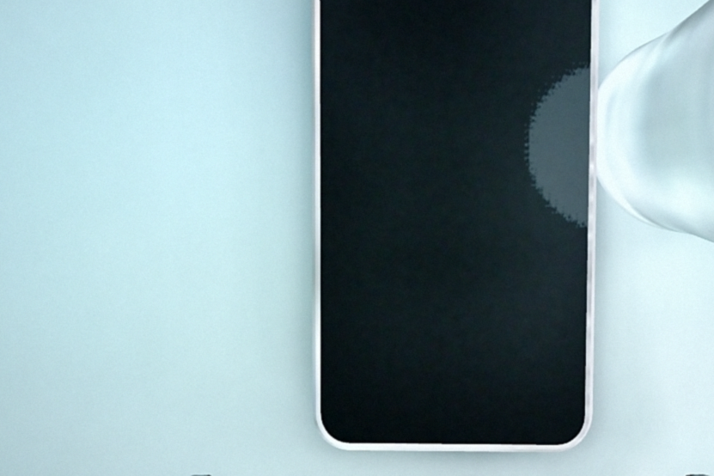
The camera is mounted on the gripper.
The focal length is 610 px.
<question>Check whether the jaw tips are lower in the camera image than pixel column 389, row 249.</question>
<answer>Yes.</answer>
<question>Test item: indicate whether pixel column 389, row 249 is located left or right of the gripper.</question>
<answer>Left, judging by the image.</answer>
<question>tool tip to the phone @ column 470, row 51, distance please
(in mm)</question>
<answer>Estimated at 90mm.</answer>
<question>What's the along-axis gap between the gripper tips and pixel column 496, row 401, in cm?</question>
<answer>Pixel column 496, row 401: 2.0cm.</answer>
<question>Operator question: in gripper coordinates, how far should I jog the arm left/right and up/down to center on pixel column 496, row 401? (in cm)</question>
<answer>Move the gripper 1.5cm right and 1.8cm down.</answer>
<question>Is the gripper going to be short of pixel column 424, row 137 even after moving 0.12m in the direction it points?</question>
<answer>no</answer>
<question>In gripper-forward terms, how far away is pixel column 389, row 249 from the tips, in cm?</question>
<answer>Around 3.8cm to go.</answer>
